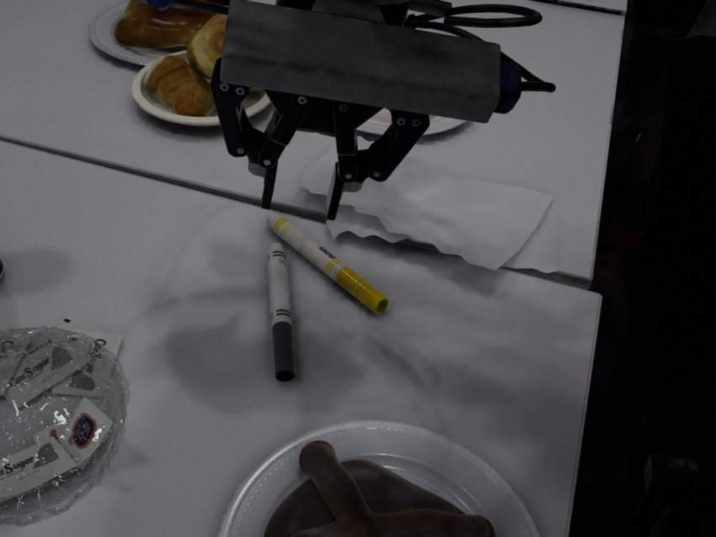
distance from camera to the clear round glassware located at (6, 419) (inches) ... 17
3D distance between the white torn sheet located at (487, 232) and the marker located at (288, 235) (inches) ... 7
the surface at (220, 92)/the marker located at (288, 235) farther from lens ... marker located at (288, 235)
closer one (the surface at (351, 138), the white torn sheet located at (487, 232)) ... surface at (351, 138)
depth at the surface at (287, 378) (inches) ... 22
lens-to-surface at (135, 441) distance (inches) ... 21
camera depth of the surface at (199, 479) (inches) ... 20
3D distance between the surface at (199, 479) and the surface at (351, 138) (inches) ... 9
